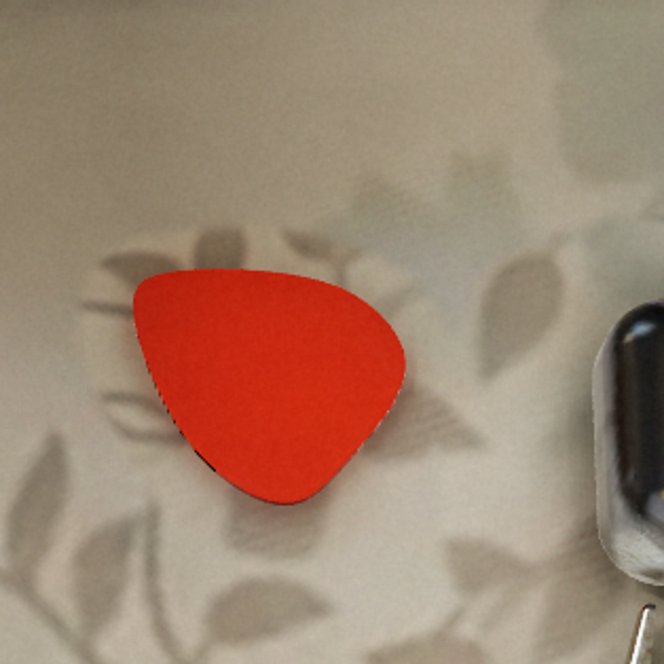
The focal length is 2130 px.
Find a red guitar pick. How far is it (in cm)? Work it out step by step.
Location: (227, 375)
Edges: (164, 272), (359, 448)
Span in the image = √((359 − 164)² + (448 − 272)²) = 263 px
Real span ≈ 3.0 cm
Distance = focal length × real span ÷ span in the image = 2130 × 3.0 ÷ 263 = 24.3 cm
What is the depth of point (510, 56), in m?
0.254
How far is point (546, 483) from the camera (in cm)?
23.4
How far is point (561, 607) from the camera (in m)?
0.229
